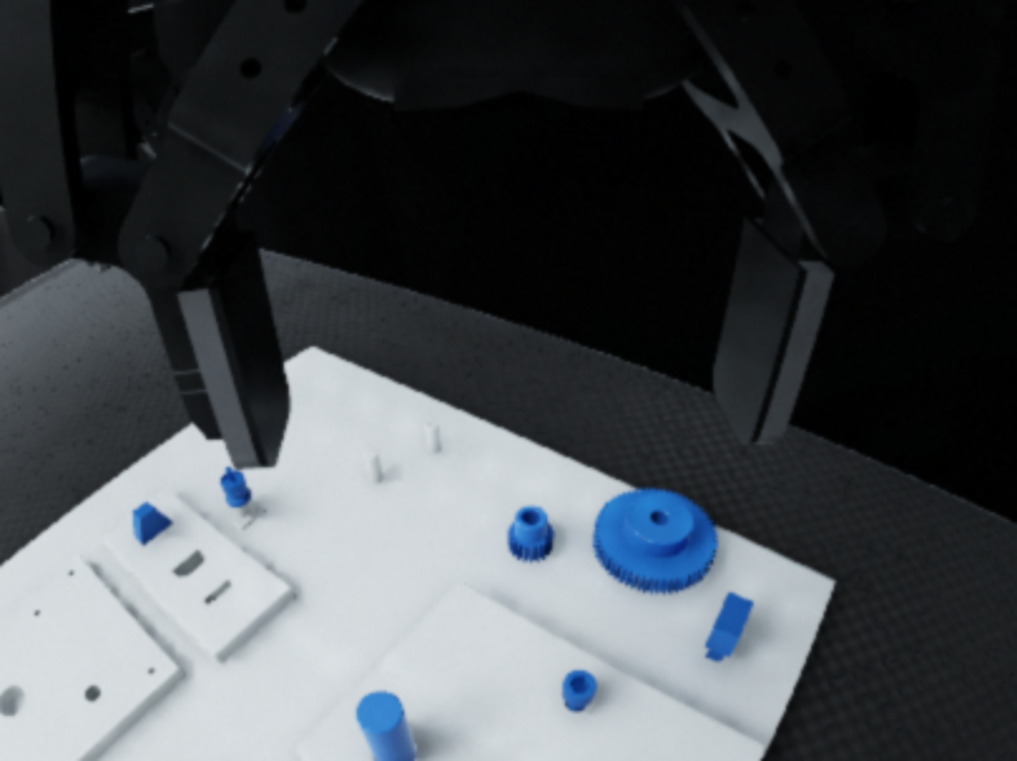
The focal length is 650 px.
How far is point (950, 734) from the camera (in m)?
0.23
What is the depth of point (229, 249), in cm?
9.1
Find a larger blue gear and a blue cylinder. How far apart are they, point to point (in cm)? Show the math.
Larger blue gear: pixel (641, 551), depth ≈ 30.0 cm
Blue cylinder: pixel (395, 737), depth ≈ 20.1 cm
Gap in the image plane ≈ 11.4 cm
Depth gap = 30.0 − 20.1 = 9.9 cm
Total distance = √(gap in the image plane² + depth gap²) = √(11.4² + 9.9²) = 15.1 cm
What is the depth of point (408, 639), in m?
0.26
